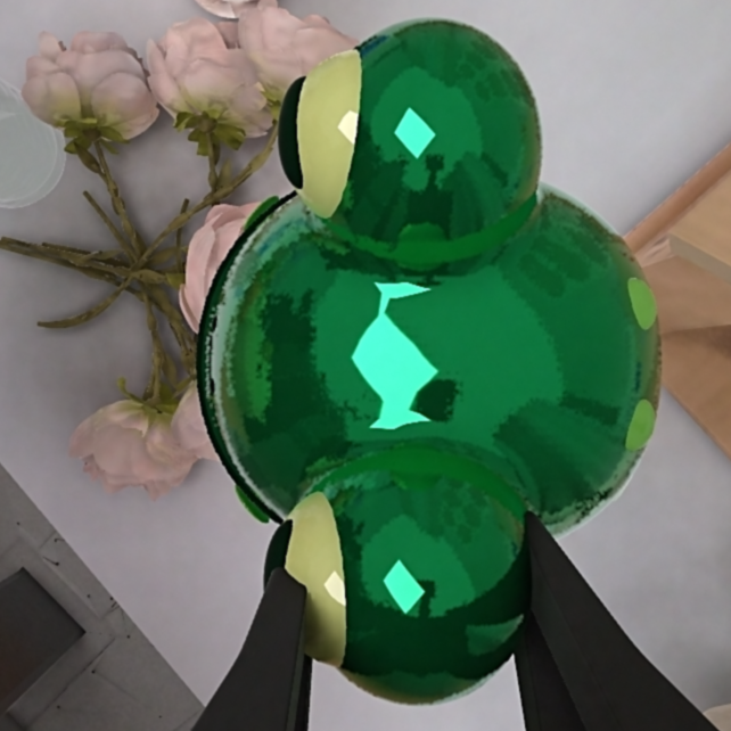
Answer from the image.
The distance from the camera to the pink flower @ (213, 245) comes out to 15.3 inches.
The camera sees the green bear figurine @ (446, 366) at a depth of 4.5 inches.
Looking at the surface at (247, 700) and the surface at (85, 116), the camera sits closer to the surface at (247, 700).
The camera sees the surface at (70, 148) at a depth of 17.4 inches.
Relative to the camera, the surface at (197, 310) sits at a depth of 15.3 inches.
